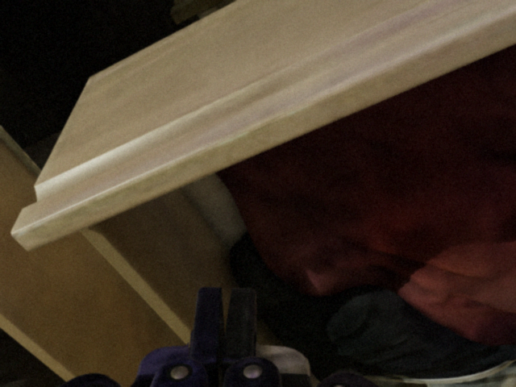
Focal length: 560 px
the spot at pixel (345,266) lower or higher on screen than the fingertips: higher
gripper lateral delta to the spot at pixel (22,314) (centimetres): left 17
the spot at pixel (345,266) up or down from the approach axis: down
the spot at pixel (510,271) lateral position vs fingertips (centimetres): right 20
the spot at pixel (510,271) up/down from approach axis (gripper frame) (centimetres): down 11
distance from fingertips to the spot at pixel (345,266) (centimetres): 31
